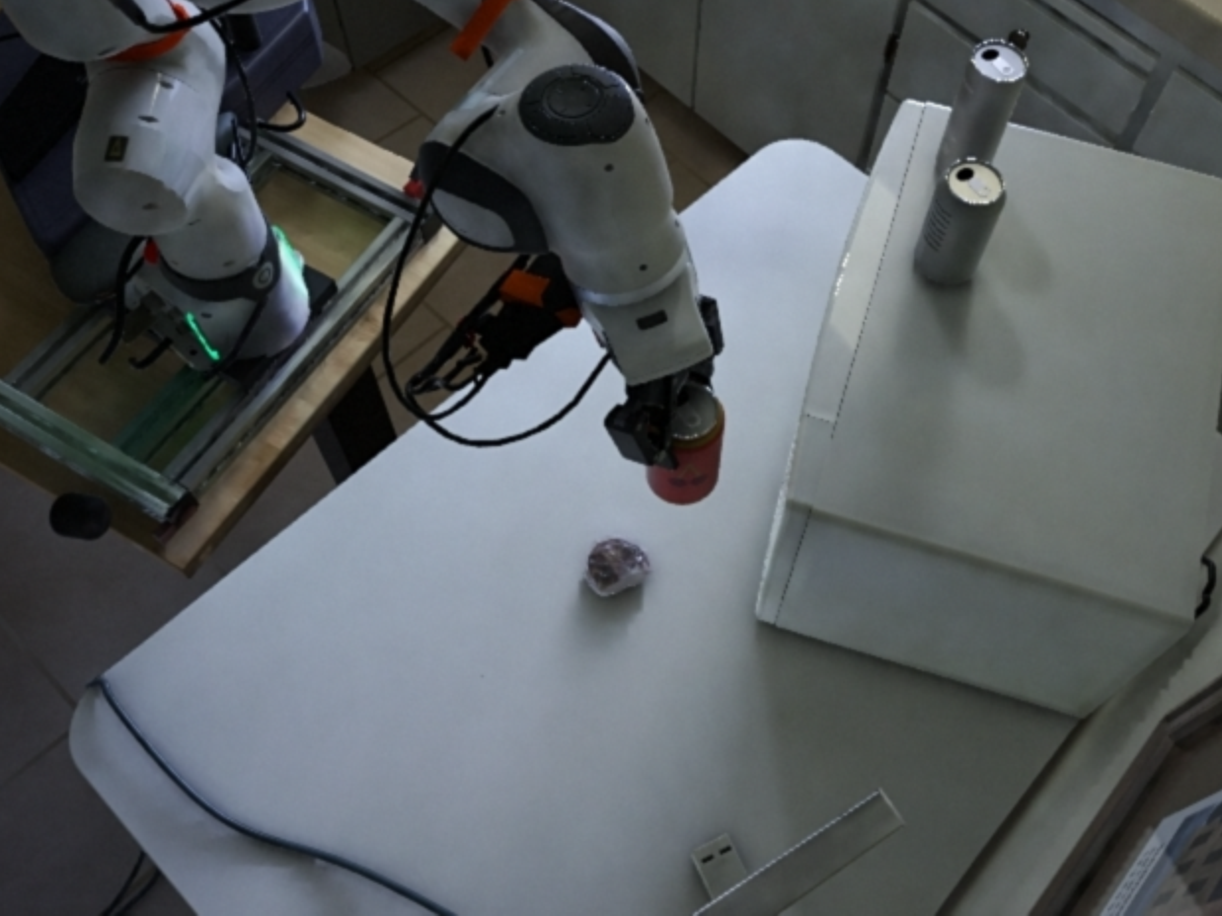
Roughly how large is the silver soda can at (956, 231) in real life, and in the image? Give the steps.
True span ~ 12.7 cm
Edges: (938, 282), (983, 160)
Span in pixels = sqrt((983 - 938)**2 + (282 - 160)**2) = 130 px
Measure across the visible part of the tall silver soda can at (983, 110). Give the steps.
True span ~ 5.6 cm
Edges: (953, 100), (1008, 119)
Span in pixels = sqrt((1008 - 953)**2 + (119 - 100)**2) = 58 px
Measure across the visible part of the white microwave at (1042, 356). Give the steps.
True span ~ 58.9 cm
Edges: (960, 680), (1096, 146)
Span in pixels = sqrt((1096 - 960)**2 + (680 - 146)**2) = 551 px
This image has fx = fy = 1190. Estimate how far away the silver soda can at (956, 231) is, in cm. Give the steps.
Depth = focal length * true span / span in pixels = 1190 * 12.7 / 130 = 116.3 cm
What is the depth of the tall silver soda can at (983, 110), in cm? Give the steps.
Depth = focal length * true span / span in pixels = 1190 * 5.6 / 58 = 114.9 cm
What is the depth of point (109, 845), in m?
1.87
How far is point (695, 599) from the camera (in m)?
1.34
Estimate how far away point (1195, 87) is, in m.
1.64
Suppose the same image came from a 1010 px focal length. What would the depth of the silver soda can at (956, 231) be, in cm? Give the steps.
Depth = focal length * true span / span in pixels = 1010 * 12.7 / 130 = 98.7 cm
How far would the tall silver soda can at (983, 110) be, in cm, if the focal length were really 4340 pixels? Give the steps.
Depth = focal length * true span / span in pixels = 4340 * 5.6 / 58 = 419.0 cm
